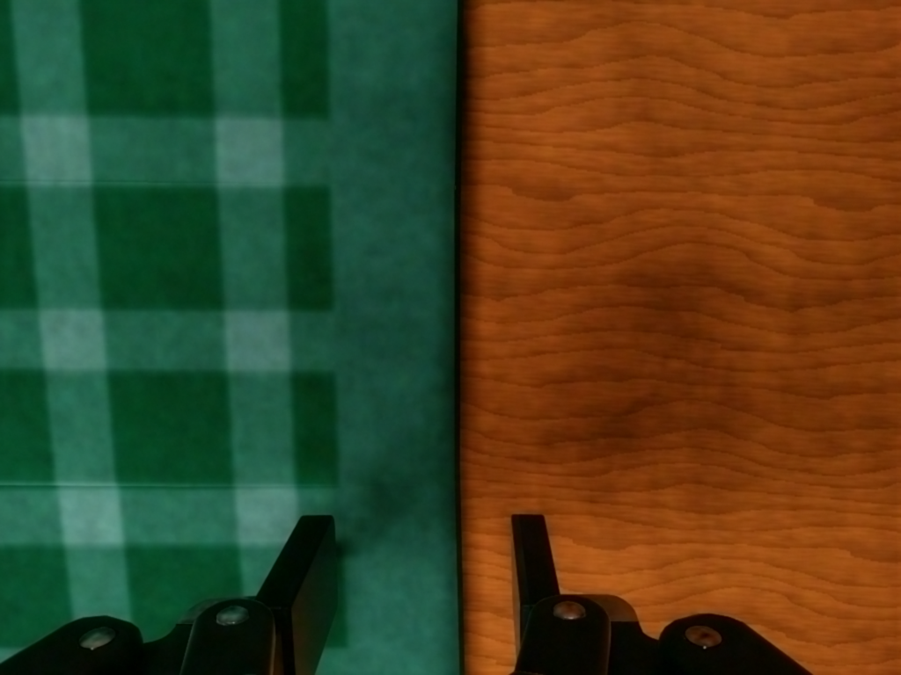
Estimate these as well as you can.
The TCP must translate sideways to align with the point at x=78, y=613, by 8 cm to the left.
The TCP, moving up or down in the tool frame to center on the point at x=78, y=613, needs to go 2 cm down.
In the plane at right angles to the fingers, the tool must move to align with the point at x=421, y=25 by 0 cm to the left and 11 cm up.
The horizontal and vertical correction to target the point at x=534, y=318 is 2 cm to the right and 5 cm up.
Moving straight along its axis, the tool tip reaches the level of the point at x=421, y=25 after 1 cm.
